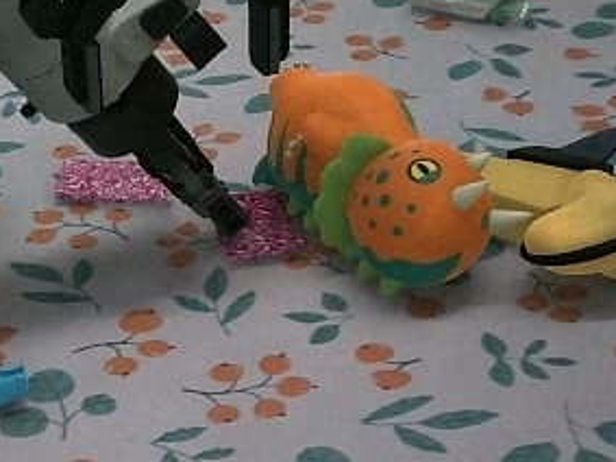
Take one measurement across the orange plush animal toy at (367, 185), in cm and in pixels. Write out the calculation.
Physical span ≈ 10.1 cm
Opposite edges: (321, 239), (417, 129)
Span in the image = √((417 − 321)² + (239 − 129)²) = 146 px
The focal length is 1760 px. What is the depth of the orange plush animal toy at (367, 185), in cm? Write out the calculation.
Depth = focal length × physical span ÷ span in the image = 1760 × 10.1 ÷ 146 = 121.8 cm
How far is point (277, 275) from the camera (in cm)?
122.8
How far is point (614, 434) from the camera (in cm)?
105.7
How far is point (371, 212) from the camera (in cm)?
116.4
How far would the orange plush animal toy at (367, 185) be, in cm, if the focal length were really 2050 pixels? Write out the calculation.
Depth = focal length × physical span ÷ span in the image = 2050 × 10.1 ÷ 146 = 141.8 cm
